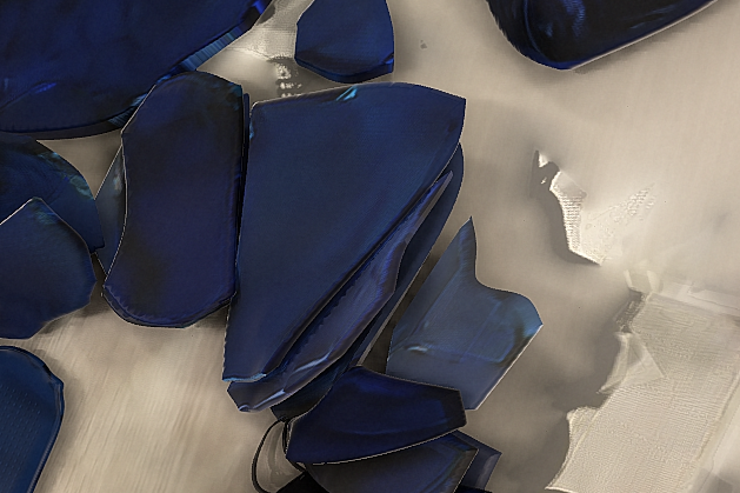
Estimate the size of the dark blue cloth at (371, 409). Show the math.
Real size ≈ 11.1 cm
Opposite edges: (288, 428), (459, 389)
Size in pixels = sqrt((459 - 288)^2 + (428 - 389)^2) = 175 px
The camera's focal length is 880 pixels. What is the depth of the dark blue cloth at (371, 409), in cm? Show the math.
Depth = focal length * real size / size in pixels = 880 * 11.1 / 175 = 55.8 cm
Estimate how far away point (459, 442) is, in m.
0.557
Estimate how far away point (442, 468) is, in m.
0.547
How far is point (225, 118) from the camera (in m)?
0.633
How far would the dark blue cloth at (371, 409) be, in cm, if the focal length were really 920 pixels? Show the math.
Depth = focal length * real size / size in pixels = 920 * 11.1 / 175 = 58.4 cm
